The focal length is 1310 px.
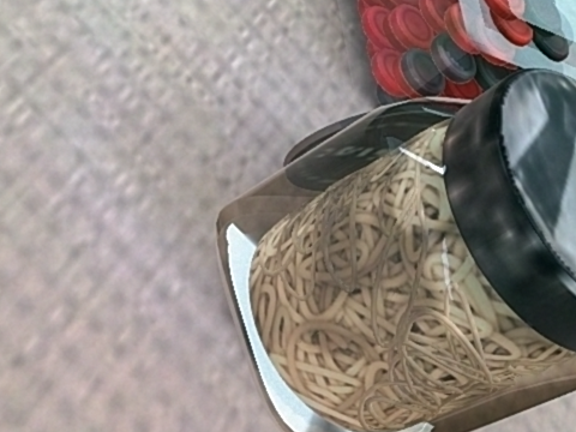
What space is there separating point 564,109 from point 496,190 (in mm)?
39

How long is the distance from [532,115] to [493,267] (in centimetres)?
3.8

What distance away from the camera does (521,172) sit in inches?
11.35

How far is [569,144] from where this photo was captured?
30.7 centimetres

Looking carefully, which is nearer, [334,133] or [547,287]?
[547,287]

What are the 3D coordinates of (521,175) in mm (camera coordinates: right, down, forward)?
(51, -9, 288)

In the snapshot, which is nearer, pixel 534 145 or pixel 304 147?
pixel 534 145

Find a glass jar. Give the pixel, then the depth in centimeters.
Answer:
[330,240], 31.2 centimeters

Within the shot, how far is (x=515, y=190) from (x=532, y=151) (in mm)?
15

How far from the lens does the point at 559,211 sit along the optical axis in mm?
291

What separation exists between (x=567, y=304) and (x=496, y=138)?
0.128 feet

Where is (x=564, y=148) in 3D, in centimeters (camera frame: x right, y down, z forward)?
(6.4, -1.6, 30.5)

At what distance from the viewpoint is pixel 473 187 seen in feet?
0.956

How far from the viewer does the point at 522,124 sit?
298 millimetres

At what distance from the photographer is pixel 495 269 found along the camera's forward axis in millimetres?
290

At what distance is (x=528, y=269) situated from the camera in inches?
11.24

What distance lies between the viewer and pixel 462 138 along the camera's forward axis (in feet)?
0.982
